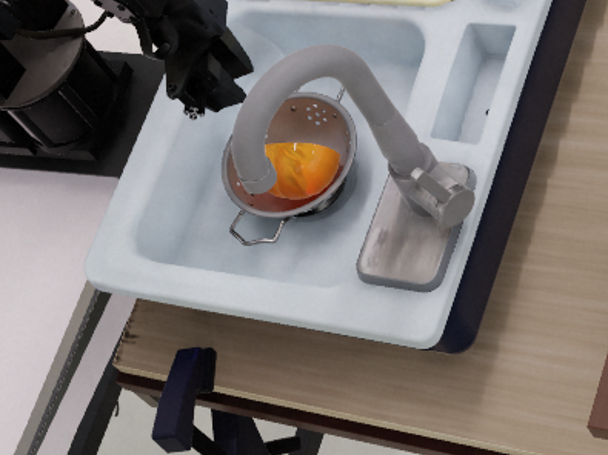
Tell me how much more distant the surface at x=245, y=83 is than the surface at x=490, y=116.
~0.167 meters
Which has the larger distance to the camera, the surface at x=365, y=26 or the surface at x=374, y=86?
the surface at x=365, y=26
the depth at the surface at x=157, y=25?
~0.956 meters
